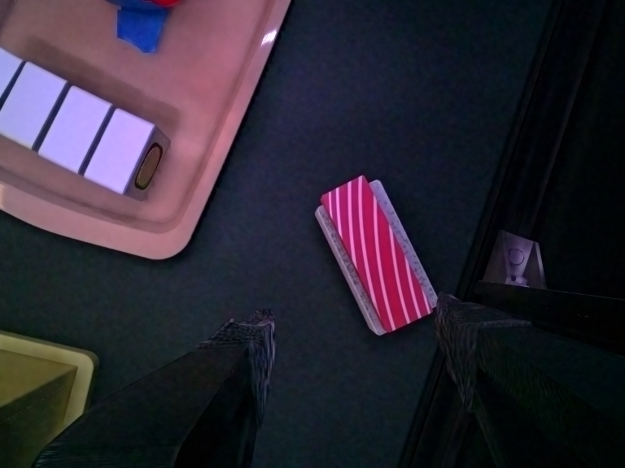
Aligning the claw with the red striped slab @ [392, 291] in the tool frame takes 1.2 inches to the right and 2.2 inches down.
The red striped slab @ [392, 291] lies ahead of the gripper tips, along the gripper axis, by 3.7 inches.
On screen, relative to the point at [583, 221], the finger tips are lower.
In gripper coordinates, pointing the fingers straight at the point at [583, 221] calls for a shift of 4.4 inches to the right and 0.6 inches down.
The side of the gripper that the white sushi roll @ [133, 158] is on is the left.
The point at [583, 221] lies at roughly 9.3 inches from the camera.
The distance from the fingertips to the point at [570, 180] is 6.9 inches.
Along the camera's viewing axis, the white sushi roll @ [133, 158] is 9.7 inches out.
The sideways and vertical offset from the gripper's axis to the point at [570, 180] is 4.7 inches to the right and 0.4 inches down.
